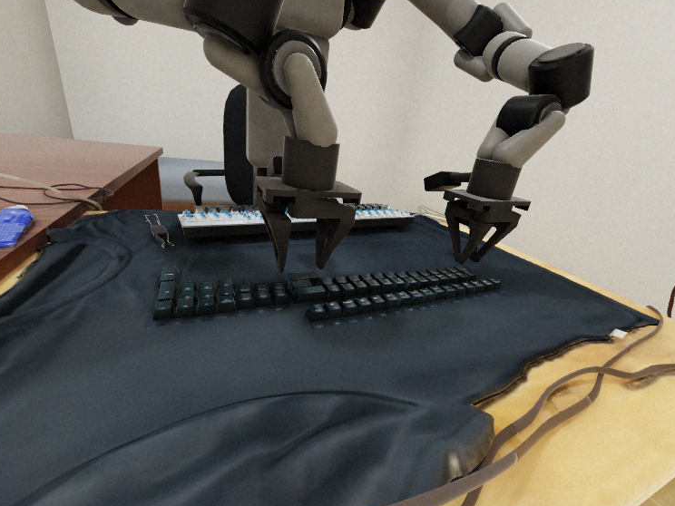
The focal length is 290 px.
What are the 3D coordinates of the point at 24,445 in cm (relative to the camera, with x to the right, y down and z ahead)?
(-17.1, 10.5, 15.8)

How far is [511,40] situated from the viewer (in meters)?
0.47

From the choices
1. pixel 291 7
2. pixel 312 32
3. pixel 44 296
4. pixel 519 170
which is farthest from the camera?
pixel 312 32

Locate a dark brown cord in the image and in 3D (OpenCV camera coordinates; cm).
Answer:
(490, 458), at (9.6, 12.9, 18.4)

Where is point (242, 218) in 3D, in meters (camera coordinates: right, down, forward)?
(-0.154, -0.055, 0.471)

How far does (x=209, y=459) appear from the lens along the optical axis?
0.523 ft

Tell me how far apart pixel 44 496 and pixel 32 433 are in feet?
0.16

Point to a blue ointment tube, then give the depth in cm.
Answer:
(8, 222), 34.9 cm

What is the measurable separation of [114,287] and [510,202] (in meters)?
0.47

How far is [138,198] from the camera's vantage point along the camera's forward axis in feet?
4.01

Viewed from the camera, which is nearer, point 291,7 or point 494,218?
point 494,218

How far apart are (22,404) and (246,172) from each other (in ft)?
4.69

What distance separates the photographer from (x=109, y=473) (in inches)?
5.72

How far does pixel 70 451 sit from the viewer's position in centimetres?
15.9

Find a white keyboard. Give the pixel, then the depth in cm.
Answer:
[239, 225], 43.8 cm

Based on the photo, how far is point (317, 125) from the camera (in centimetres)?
25.9

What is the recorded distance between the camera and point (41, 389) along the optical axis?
18.9cm

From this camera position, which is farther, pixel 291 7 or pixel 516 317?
pixel 291 7

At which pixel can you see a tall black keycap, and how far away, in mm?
[167,292], 288 mm

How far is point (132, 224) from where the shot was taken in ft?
1.51

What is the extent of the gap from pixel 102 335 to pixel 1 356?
0.06 meters
